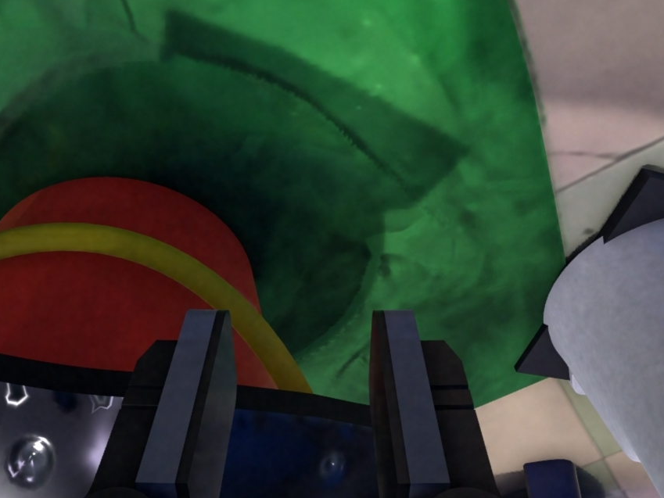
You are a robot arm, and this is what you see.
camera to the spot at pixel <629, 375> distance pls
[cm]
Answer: The spot at pixel <629, 375> sits about 37.5 centimetres away.
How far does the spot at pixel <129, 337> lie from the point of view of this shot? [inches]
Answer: Close to 9.6 inches.
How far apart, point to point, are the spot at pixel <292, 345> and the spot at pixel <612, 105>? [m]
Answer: Around 0.248 metres.
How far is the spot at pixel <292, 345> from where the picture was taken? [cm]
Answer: 45.0 centimetres.
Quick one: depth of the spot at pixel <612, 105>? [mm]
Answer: It's about 368 millimetres away.
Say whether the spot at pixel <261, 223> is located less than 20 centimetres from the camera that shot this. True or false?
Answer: False
